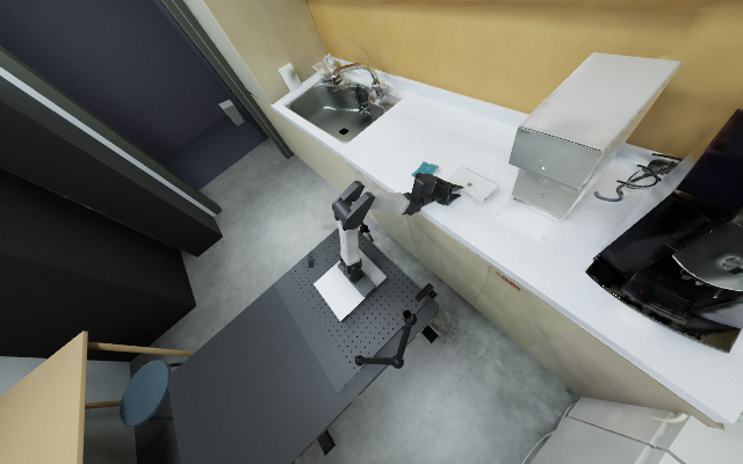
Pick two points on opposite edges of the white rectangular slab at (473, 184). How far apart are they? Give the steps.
True span ≈ 18.1 cm
Edges: (452, 174), (492, 194)
Apparent span = sqrt((492 - 452)^2 + (194 - 174)^2) = 45 px
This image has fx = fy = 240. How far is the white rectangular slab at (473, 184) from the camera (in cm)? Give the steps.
Distance from the camera = focal length * true span / apparent span = 240 * 18.1 / 45 = 96.5 cm
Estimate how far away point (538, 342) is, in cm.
107.3
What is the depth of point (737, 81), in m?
0.58
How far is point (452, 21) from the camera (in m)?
1.00
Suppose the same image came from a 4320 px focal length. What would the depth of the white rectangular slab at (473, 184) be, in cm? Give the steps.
Distance from the camera = focal length * true span / apparent span = 4320 * 18.1 / 45 = 1737.6 cm
